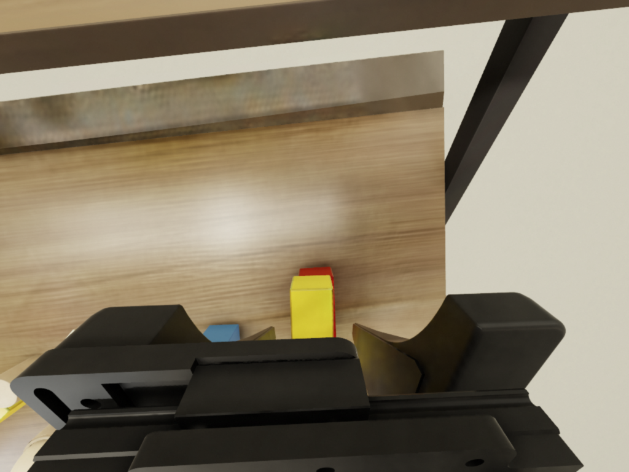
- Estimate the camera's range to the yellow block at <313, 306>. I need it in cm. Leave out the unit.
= 15.3
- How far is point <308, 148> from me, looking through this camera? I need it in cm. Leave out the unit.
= 19.2
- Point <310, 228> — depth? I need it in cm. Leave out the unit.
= 20.3
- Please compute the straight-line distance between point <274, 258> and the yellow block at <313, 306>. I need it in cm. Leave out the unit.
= 7.2
